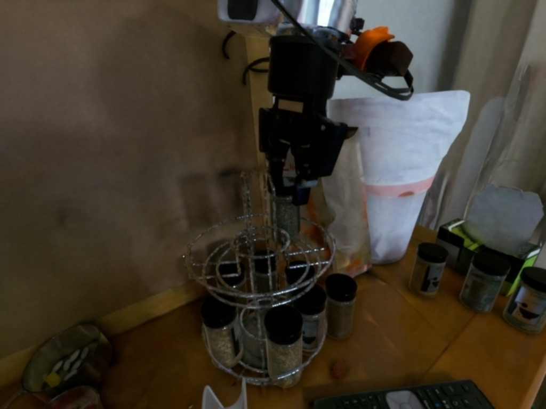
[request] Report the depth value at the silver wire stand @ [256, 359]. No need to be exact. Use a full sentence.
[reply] The silver wire stand @ [256, 359] lies at roughly 33 centimetres from the camera.
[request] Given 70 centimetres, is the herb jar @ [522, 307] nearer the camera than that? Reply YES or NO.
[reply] YES
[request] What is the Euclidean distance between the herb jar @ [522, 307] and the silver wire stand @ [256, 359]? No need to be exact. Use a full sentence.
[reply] The distance separating the herb jar @ [522, 307] and the silver wire stand @ [256, 359] is roughly 39 centimetres.
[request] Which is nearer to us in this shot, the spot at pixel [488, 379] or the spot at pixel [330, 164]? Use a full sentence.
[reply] From the camera's viewpoint, the closer of the spot at pixel [488, 379] and the spot at pixel [330, 164] is the spot at pixel [330, 164].
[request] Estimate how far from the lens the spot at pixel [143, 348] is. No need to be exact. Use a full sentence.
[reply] The camera is separated from the spot at pixel [143, 348] by 36 centimetres.
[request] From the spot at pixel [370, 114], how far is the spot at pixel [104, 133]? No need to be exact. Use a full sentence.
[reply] The spot at pixel [104, 133] lies at a distance from the spot at pixel [370, 114] of about 38 centimetres.
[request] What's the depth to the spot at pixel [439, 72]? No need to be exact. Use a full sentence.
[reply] Relative to the camera, the spot at pixel [439, 72] sits at a depth of 92 centimetres.
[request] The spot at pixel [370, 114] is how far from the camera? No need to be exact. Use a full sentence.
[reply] The spot at pixel [370, 114] lies at roughly 38 centimetres from the camera.
